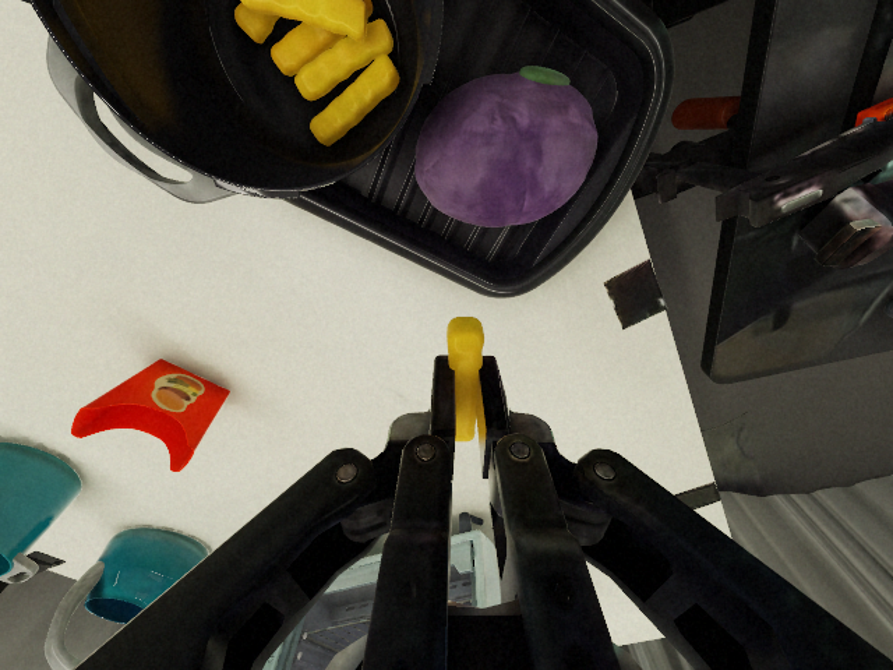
Would the gripper still be short of the red container at (161, 402) after advancing 18 cm in the direction it points? Reply YES or NO.
Answer:
NO
how far the yellow fry at (341, 63) from gripper fingers
(Unit: cm) Round it.
Answer:
The Euclidean distance from the gripper fingertips to the yellow fry at (341, 63) is 16 cm.
What lateral correction lines the TCP up with the red container at (161, 402)? (Unit: cm) Round it.
Answer:
With respect to the gripper tips, the lateral displacement of the red container at (161, 402) is 23 cm left.
How far would my fingertips travel in a straight line to get to the purple vegetable at (521, 130)? (Unit: cm) Round it.
Answer:
The gap between the jaw tips and the purple vegetable at (521, 130) is about 10 cm.
